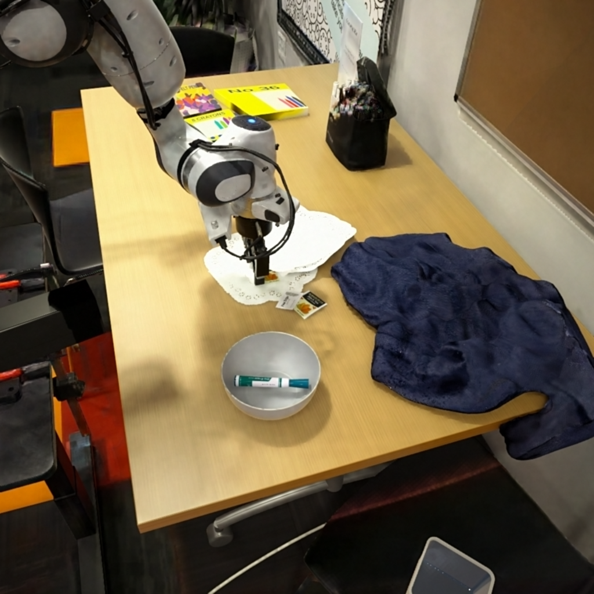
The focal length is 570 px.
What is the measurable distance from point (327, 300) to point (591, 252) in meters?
0.54

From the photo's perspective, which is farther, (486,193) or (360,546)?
(486,193)

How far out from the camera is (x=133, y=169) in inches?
60.27

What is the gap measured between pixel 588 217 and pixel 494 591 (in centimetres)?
74.3

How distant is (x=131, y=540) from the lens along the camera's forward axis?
156.3 cm

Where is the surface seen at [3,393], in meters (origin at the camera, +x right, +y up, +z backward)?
(-0.448, -0.147, -0.876)

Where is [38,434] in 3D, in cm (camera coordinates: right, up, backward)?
(-37.9, -20.1, -84.2)

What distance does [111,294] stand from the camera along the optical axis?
1.19m

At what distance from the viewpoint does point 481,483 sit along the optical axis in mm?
1210

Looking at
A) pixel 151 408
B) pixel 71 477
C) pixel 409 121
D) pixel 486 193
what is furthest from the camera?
pixel 409 121

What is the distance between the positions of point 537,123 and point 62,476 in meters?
1.29

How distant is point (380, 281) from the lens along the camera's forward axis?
3.867 feet

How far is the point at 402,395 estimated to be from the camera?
101.4 centimetres

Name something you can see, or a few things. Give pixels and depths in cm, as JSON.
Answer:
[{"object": "navy blue cloth", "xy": [444, 303], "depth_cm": 115.5}, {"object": "marker", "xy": [255, 380], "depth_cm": 100.2}, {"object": "white paper doilies", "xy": [228, 270], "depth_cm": 125.2}, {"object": "doily", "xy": [308, 253], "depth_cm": 129.5}, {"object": "yellow box", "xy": [261, 97], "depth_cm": 179.9}]

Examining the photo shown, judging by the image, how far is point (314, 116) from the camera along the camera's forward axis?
5.813 feet

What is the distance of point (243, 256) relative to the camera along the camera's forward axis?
1.00 m

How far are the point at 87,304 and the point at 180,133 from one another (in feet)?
2.38

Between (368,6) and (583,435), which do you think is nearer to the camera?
(583,435)
